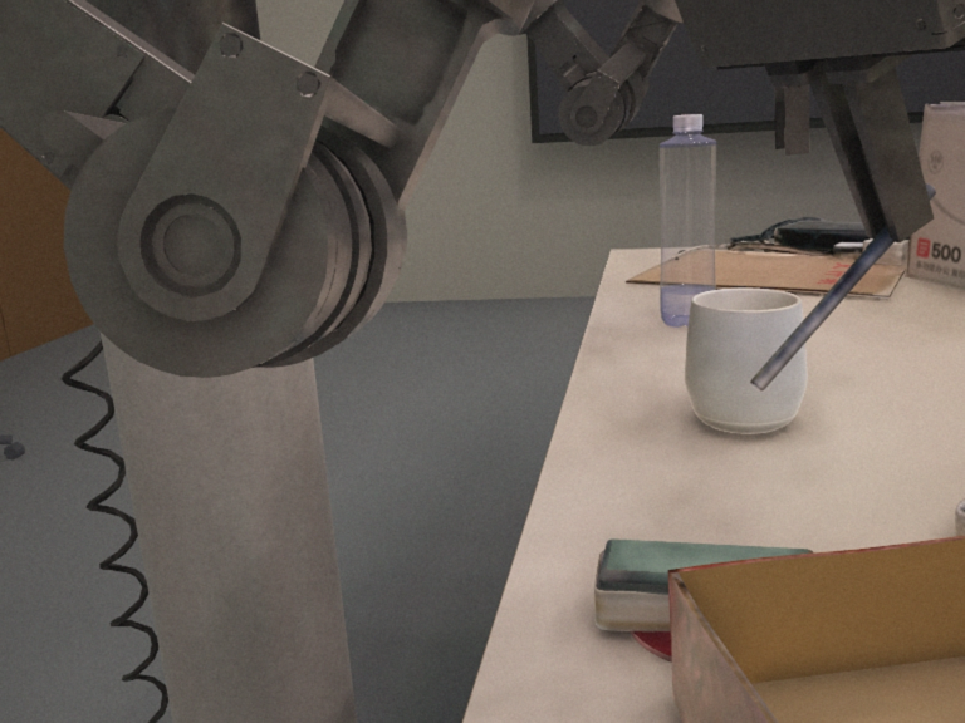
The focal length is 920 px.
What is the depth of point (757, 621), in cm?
40.4
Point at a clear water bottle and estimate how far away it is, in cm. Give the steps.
Position in the image: (682, 279)
Edge pixels: (660, 228), (714, 228)
Span in pixels = 714 − 660 = 54 px
Actual span ≈ 6.0 cm
Distance from the camera = focal length × actual span / span in pixels = 920 × 6.0 / 54 = 102.2 cm
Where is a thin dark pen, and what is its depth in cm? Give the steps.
Position in the image: (760, 378)
Edge pixels: (754, 387), (889, 234)
Span in pixels = √((889 − 754)² + (387 − 234)²) = 204 px
Actual span ≈ 10.3 cm
Distance from the camera = focal length × actual span / span in pixels = 920 × 10.3 / 204 = 46.5 cm
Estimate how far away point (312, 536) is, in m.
0.744
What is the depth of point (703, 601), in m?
0.397
